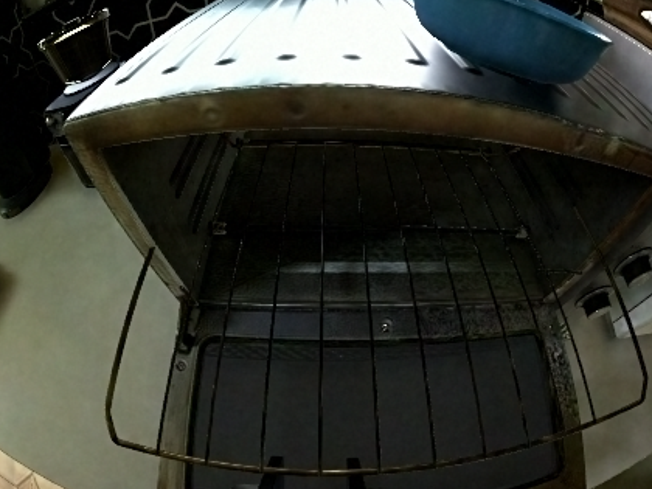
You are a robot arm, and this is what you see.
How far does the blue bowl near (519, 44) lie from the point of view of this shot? That's 9.3 centimeters.
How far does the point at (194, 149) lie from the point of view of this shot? That's 23.9 centimeters.
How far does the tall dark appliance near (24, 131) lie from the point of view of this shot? That's 38.5 centimeters.
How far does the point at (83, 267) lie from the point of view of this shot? That's 35.4 centimeters.
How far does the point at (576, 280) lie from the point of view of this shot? That's 21.6 centimeters.
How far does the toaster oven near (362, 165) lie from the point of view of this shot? That's 36.1 centimeters.
